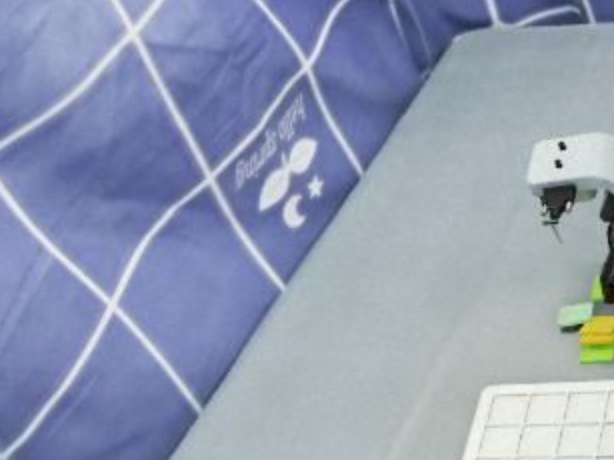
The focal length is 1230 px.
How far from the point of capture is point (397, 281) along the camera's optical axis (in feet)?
3.554

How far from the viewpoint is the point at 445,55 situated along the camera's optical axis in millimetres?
1346

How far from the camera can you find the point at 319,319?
1.087 m

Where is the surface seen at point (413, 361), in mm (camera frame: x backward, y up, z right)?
(-996, -107, 87)

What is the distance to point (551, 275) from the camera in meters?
1.007

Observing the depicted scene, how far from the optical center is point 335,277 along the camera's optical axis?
1.124 meters

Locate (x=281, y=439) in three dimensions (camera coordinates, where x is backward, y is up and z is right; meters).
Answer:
(-0.991, -0.168, -0.021)

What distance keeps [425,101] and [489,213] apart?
0.742 ft

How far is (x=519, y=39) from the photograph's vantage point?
1.310 m

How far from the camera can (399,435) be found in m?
0.940

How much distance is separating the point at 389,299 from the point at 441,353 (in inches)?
3.77

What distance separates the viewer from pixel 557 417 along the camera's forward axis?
88.3cm

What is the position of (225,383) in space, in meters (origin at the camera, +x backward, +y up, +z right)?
(-1.073, -0.133, -0.070)

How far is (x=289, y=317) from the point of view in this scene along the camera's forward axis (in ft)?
3.632
